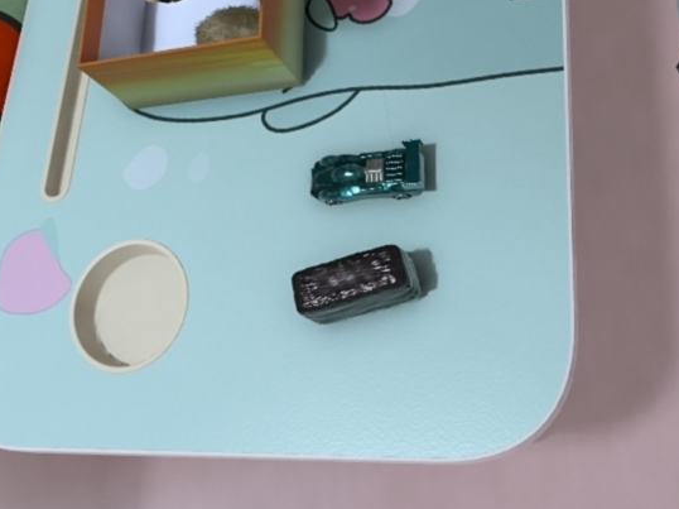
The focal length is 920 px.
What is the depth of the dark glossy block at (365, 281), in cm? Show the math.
Real span ≈ 6.9 cm
Edge pixels: (294, 301), (415, 269)
Span in the image = sqrt((415 - 294)^2 + (301 - 269)^2) = 125 px
Distance = focal length * real span / span in the image = 920 * 6.9 / 125 = 50.8 cm
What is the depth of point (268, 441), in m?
0.51
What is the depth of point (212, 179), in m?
0.59
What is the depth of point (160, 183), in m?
0.60
